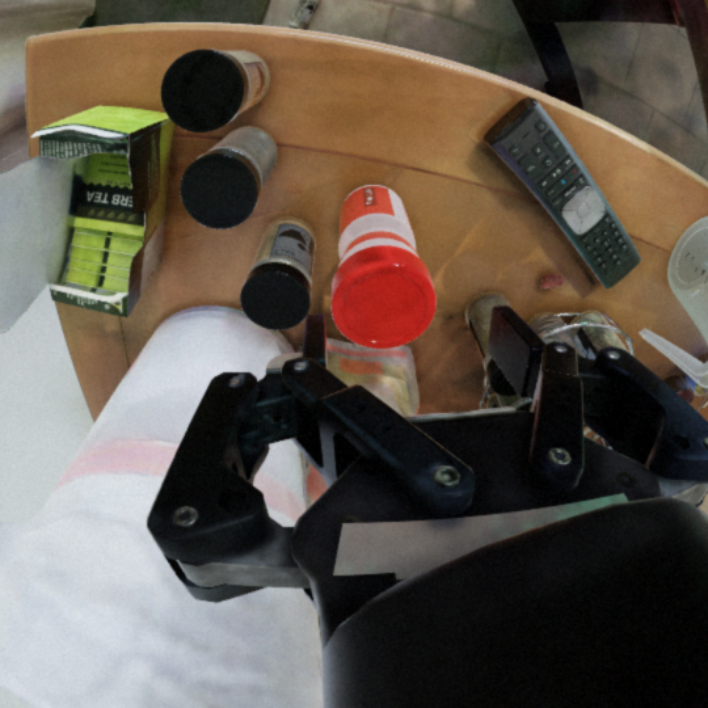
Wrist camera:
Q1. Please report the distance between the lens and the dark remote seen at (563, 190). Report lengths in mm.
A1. 266 millimeters

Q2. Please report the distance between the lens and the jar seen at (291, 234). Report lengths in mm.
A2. 281 millimeters

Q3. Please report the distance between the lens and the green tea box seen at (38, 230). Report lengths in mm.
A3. 206 millimeters

